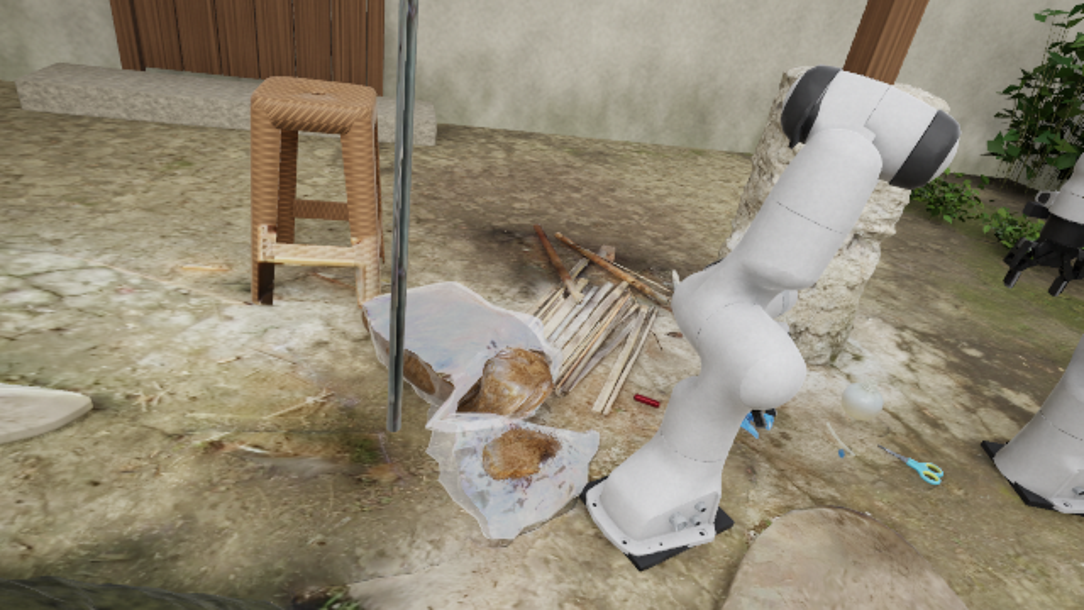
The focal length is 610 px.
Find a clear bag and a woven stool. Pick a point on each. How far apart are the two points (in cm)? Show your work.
Clear bag: at (541, 495), depth: about 94.0 cm
Woven stool: at (319, 99), depth: about 124.3 cm
Difference across the image: about 85.0 cm
Depth difference = 124.3 - 94.0 = 30.3 cm
Total distance = sqrt(difference across the image^2 + depth difference^2) = sqrt(85.0^2 + 30.3^2) = 90.2 cm
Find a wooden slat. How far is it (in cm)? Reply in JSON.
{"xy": [581, 321], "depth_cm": 149.4}
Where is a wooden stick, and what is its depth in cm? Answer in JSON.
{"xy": [546, 241], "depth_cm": 184.1}
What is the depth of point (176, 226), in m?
1.624
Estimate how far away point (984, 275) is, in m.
2.231
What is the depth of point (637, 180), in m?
2.607
